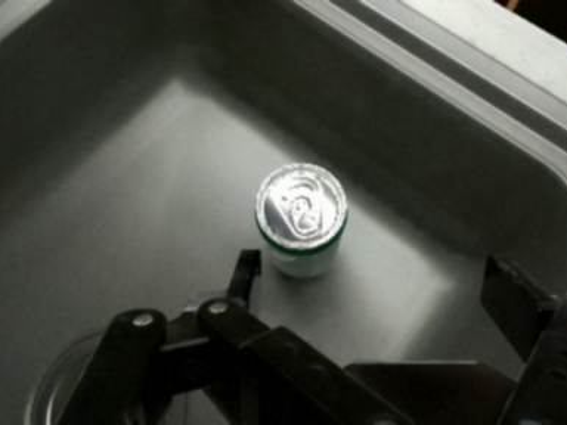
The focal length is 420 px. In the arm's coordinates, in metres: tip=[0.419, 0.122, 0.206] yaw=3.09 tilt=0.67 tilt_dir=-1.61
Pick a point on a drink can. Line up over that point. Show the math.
Drink can: at (294, 208)
Going straight down, the gripper lands at: (335, 304)
Gap right in the picture ≈ -0.031 m
Gap up in the picture ≈ 0.044 m
Picture right, in the arm's axes = (cos(yaw), sin(yaw)) = (cos(3.09), sin(3.09)) = (-0.999, 0.052)
Picture up, in the arm's axes = (-sin(yaw), cos(yaw)) = (-0.052, -0.999)
Move = gap right × picture right + gap up × picture up = -0.031 × (-0.999, 0.052) + 0.044 × (-0.052, -0.999) = (0.029, -0.046) m
Goal = tip + move = (0.419, 0.122) + (0.029, -0.046) = (0.448, 0.076) m
Length of the move = √(0.029² + (-0.046)²) = 0.054 m
Lined up to begin with (within 0.02 m)? 0.054 ≥ 0.02, so no
